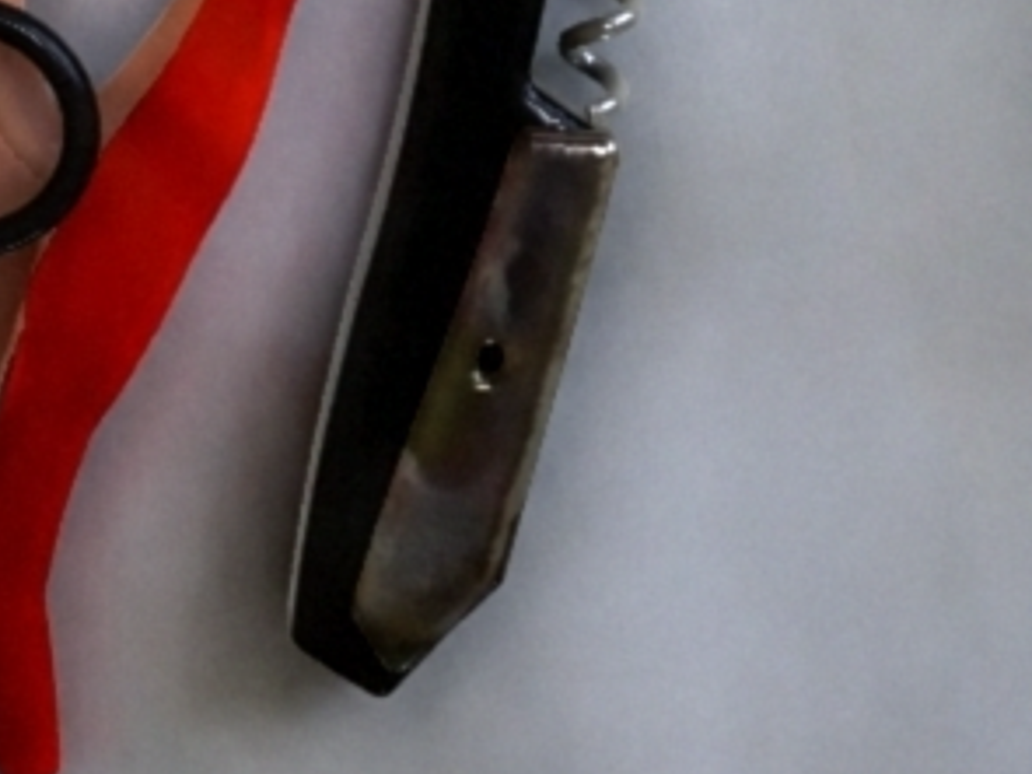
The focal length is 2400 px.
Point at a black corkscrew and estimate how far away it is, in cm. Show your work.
Location: (536, 197)
Endpoints: (402, 81), (608, 128)
Span in pixels = sqrt((608 - 402)**2 + (128 - 81)**2) = 211 px
Physical span ~ 2.3 cm
Depth = focal length * physical span / span in pixels = 2400 * 2.3 / 211 = 26.2 cm
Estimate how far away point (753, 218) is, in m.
0.273
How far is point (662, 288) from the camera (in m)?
0.275
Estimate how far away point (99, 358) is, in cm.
26.1
